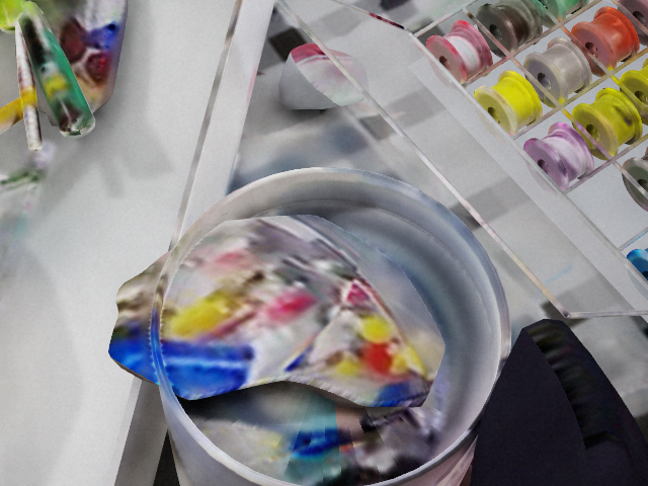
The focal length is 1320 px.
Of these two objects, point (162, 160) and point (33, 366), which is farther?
point (162, 160)

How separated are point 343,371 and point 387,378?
0.010m

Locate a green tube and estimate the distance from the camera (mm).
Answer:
[71,96], 390 mm

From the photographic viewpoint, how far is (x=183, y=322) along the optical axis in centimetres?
30.1

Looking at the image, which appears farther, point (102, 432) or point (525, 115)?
point (525, 115)

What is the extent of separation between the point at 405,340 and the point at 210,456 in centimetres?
5.2

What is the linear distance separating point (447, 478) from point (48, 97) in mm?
173

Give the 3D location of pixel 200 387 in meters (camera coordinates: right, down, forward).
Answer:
(-0.027, 0.032, 0.293)

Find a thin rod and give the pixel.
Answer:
(29,93)

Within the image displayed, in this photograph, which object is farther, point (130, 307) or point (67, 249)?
point (67, 249)

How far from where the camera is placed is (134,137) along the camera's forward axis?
0.414m

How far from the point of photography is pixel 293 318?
0.981ft

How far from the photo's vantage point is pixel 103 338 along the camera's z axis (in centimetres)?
38.1

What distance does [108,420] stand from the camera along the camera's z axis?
0.370 m

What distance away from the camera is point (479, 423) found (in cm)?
29.0

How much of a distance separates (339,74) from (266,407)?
13.6 centimetres

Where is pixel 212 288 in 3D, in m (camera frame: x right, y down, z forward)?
(-0.026, 0.010, 0.306)

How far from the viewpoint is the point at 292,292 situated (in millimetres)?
303

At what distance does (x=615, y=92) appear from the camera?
406 millimetres
